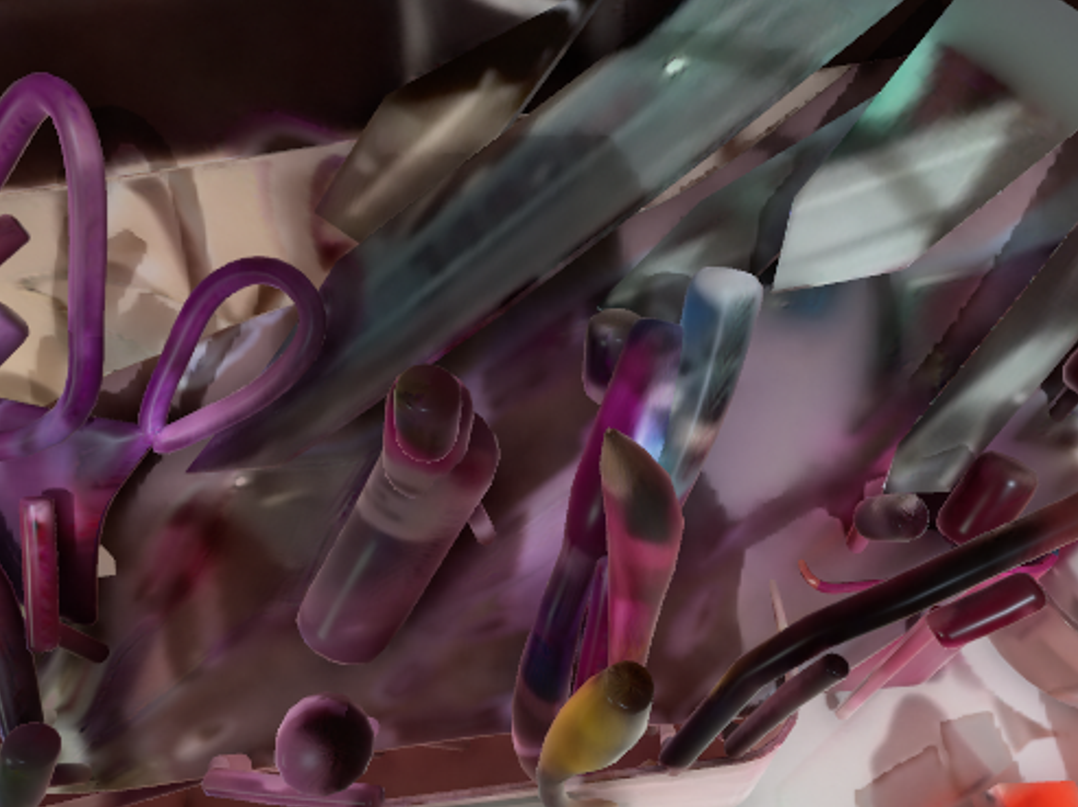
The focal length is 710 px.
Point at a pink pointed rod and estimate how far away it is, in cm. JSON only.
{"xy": [633, 471], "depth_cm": 9.1}
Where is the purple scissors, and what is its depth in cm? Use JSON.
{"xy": [7, 442], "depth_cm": 15.3}
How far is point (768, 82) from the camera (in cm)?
13.5
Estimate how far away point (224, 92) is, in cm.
16.0
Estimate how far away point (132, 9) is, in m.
0.144
